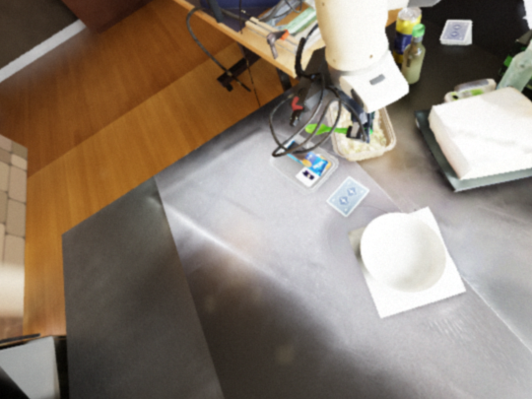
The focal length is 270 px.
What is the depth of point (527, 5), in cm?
77.4
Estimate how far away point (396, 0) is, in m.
0.371
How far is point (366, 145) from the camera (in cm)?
66.8
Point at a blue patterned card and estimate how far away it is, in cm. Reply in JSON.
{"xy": [345, 192], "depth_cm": 67.2}
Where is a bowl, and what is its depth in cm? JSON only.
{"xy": [408, 267], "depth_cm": 55.2}
